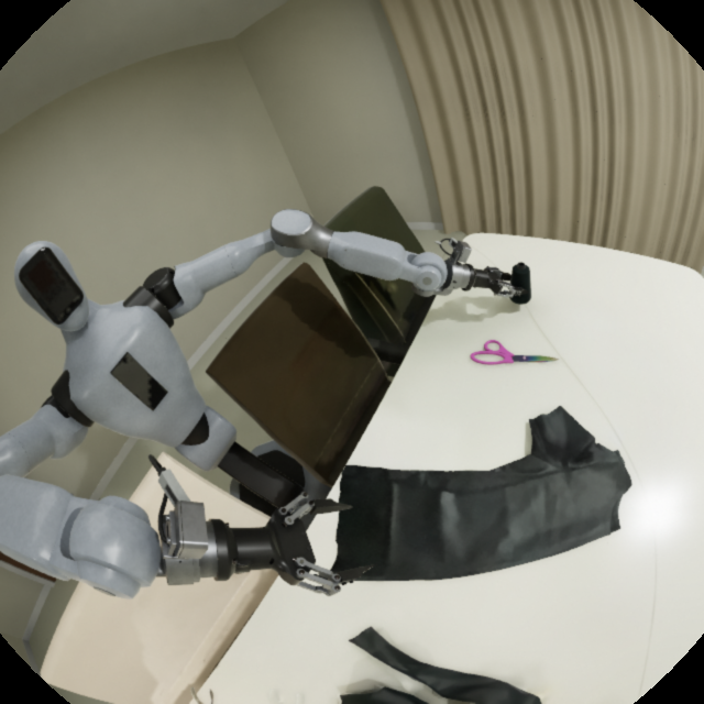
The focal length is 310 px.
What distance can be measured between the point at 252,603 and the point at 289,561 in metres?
0.75

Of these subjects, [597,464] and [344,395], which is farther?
[344,395]

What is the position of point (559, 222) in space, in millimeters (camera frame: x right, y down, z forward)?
(1667, -1039, 1960)

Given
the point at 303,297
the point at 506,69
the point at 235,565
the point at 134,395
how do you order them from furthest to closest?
the point at 506,69, the point at 303,297, the point at 134,395, the point at 235,565

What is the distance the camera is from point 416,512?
0.56 metres

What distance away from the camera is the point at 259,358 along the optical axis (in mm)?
838

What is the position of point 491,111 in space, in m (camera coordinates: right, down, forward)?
(0.999, -1.725, 1.601)

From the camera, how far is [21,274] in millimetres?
325

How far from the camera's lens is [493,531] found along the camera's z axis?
1.568 ft

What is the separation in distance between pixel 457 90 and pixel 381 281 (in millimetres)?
1821

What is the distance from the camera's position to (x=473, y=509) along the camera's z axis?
1.711 ft

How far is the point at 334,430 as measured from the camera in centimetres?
100.1

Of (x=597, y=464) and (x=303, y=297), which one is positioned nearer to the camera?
(x=597, y=464)

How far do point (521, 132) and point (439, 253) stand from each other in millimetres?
1258

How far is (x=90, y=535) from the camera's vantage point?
0.16 metres

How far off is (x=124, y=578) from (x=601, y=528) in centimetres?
72.1

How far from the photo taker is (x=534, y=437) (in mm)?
557
